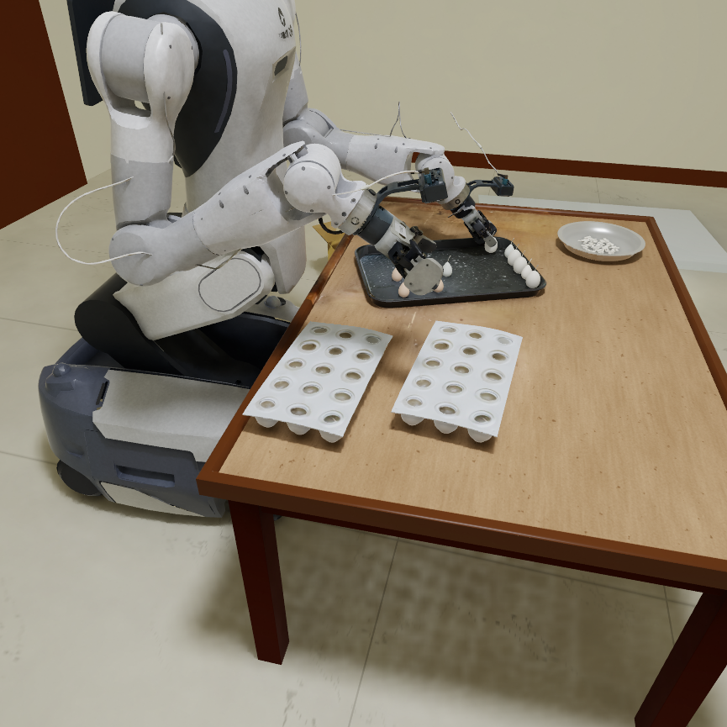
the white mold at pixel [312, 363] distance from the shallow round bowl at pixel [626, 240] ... 0.97 meters
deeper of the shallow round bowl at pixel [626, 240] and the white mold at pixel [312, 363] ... The shallow round bowl
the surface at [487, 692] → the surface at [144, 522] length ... 0.88 meters
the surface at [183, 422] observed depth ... 1.29 meters
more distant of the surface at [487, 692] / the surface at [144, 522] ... The surface at [144, 522]
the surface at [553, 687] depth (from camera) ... 1.17 meters
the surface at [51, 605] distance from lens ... 1.30 meters
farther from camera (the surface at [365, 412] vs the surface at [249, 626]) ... The surface at [249, 626]
